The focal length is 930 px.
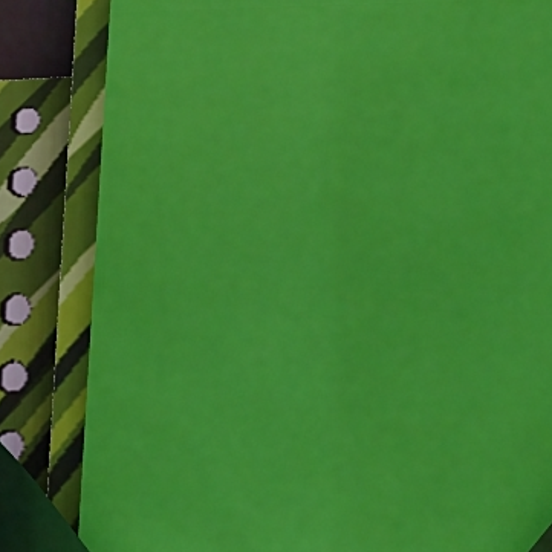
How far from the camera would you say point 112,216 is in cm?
9.9

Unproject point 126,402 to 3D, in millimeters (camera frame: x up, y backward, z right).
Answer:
(-13, -94, -15)

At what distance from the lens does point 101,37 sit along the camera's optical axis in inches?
4.17

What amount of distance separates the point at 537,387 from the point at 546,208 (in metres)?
0.018

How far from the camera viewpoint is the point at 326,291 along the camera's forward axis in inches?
3.73

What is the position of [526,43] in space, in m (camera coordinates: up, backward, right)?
(0.025, -0.099, 0.027)

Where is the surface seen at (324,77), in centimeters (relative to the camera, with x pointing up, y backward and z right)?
(2.1, -10.0, 0.5)

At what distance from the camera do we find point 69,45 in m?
0.114

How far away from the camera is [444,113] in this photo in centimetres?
9.8

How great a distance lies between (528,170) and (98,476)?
0.053m

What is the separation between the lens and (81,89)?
0.343 feet

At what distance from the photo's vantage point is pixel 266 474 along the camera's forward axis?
0.091 meters

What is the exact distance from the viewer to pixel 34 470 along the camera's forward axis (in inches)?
3.97

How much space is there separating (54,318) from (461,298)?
0.045m

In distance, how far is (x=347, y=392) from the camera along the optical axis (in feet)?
0.302
